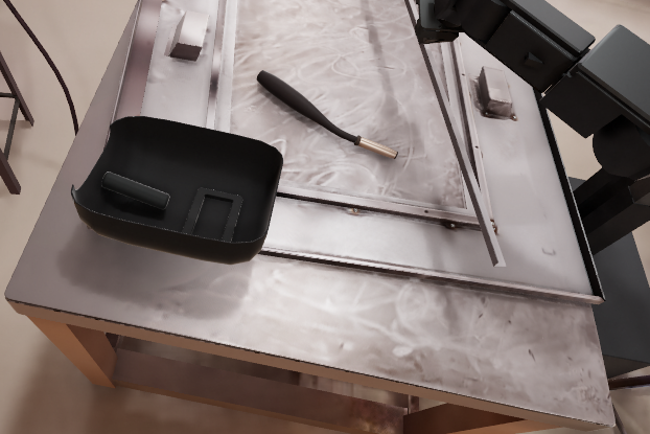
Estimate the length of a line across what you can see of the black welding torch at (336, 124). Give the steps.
Real span ≈ 29.4 cm
Edges: (257, 75), (388, 157)
Span in pixels = sqrt((388 - 257)^2 + (157 - 75)^2) = 155 px
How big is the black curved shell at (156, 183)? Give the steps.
Real span ≈ 27.3 cm
Edges: (92, 169), (272, 209)
Span in pixels = sqrt((272 - 92)^2 + (209 - 169)^2) = 184 px
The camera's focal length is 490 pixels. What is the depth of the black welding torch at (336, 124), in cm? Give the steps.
Depth = focal length * real span / span in pixels = 490 * 29.4 / 155 = 92.9 cm
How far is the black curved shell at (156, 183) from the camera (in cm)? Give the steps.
Depth = focal length * real span / span in pixels = 490 * 27.3 / 184 = 72.7 cm
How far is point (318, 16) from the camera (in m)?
1.10
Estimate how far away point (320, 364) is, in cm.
68.1
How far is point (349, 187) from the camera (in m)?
0.85
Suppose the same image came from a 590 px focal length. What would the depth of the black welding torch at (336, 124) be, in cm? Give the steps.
Depth = focal length * real span / span in pixels = 590 * 29.4 / 155 = 111.9 cm
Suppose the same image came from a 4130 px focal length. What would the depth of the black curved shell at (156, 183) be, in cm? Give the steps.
Depth = focal length * real span / span in pixels = 4130 * 27.3 / 184 = 612.8 cm
